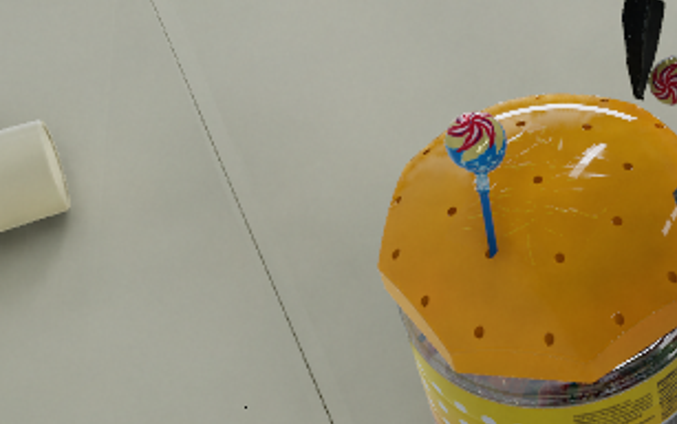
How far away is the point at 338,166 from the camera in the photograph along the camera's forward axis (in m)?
1.112

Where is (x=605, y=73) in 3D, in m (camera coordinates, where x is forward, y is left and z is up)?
(1.113, -0.161, 0.083)

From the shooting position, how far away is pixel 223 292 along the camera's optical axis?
107.1 cm

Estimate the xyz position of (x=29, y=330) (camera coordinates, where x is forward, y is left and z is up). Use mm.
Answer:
(1084, 179, -69)

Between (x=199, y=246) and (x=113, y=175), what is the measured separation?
87 mm

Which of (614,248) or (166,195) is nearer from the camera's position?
(614,248)

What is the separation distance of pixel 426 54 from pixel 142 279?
22.8 centimetres

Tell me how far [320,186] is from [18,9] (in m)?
0.285

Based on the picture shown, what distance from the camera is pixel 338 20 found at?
1189 millimetres

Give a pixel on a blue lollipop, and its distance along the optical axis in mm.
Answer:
[461, 140], 717 mm

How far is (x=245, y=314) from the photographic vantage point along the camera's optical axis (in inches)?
41.63

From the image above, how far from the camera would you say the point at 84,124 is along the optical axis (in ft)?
3.869

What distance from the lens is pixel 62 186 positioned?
1.137 metres

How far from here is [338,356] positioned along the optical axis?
1026 mm

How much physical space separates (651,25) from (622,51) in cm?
18.9

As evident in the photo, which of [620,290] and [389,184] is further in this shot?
[389,184]

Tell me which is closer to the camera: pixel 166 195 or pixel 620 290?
pixel 620 290

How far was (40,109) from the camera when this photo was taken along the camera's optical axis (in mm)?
1196
